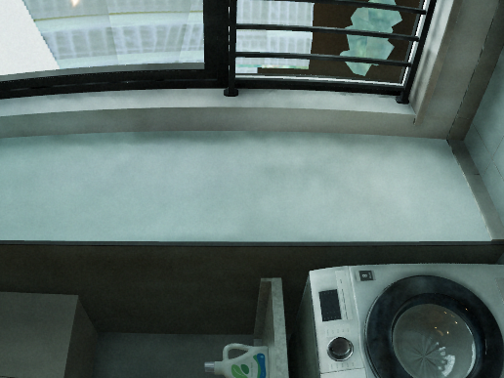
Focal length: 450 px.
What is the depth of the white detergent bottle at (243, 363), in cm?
175.8
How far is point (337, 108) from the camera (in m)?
1.820
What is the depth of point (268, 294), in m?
1.741
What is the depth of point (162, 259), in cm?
159.1
